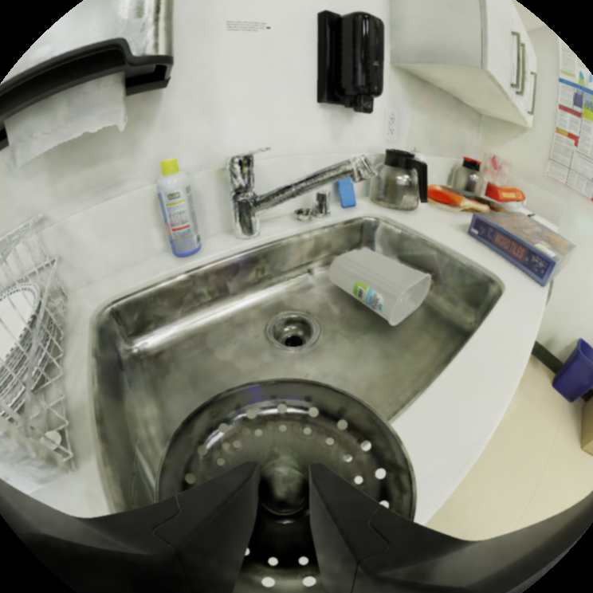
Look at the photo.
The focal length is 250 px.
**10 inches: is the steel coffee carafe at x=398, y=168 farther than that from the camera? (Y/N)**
Y

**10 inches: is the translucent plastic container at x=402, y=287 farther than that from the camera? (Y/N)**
Y

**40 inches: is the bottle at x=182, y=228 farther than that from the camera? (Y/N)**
N

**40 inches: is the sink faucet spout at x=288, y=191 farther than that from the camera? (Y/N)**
N

